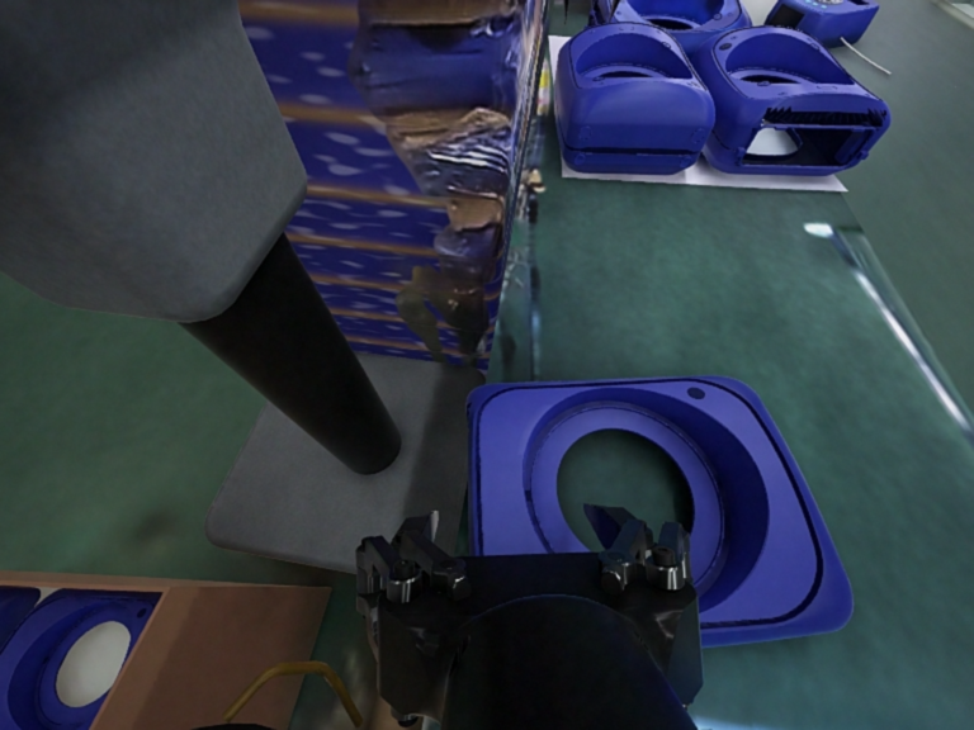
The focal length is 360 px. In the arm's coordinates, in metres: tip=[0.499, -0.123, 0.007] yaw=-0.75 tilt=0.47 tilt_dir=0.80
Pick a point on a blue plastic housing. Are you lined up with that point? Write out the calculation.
Blue plastic housing: pixel (666, 134)
Spot straight below the gripper: (508, 518)
Gap right in the image ≈ 0.210 m
Gap up in the image ≈ 0.391 m
Image right, in the arm's axes = (cos(yaw), sin(yaw)) = (cos(-0.75), sin(-0.75)) = (0.732, -0.682)
Image up, in the arm's axes = (-sin(yaw), cos(yaw)) = (0.682, 0.732)
Move = gap right × image right + gap up × image up = 0.210 × (0.732, -0.682) + 0.391 × (0.682, 0.732) = (0.420, 0.143) m
Target = tip + move = (0.499, -0.123) + (0.420, 0.143) = (0.919, 0.020) m
Distance to move = √(0.420² + 0.143²) = 0.444 m
Lined up (within 0.02 m)? 0.444 ≥ 0.02, so no
